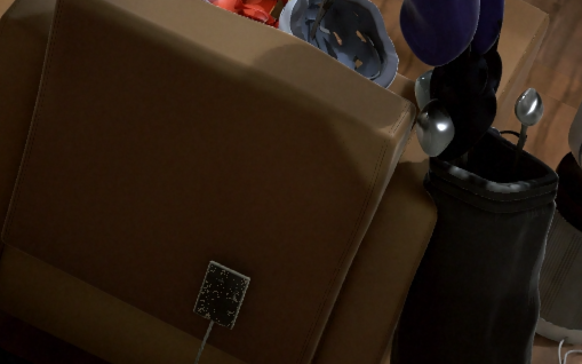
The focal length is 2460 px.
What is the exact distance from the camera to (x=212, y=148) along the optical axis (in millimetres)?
3805

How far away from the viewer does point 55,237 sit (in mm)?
4046

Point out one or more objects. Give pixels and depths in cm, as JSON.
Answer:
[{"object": "golf club", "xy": [437, 8], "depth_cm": 360.9}]

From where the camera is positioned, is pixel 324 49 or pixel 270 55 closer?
pixel 270 55

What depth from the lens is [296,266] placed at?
388.4cm

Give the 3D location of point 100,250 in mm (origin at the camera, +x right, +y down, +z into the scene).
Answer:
(-312, 111, 4024)

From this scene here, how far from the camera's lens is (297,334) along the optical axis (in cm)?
397.4

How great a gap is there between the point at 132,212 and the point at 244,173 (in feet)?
0.774

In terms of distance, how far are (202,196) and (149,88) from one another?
0.206 metres

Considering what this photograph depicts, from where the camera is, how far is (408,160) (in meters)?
3.878

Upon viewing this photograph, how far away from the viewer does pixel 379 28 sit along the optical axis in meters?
4.323

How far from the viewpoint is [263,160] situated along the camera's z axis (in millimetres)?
3781

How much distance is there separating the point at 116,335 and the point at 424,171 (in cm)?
65.7

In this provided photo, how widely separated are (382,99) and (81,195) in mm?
553

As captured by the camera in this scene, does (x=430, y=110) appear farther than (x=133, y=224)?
No

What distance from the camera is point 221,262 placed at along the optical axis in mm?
3943

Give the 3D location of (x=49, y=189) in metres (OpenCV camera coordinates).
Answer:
(-0.391, 0.012, 3.986)
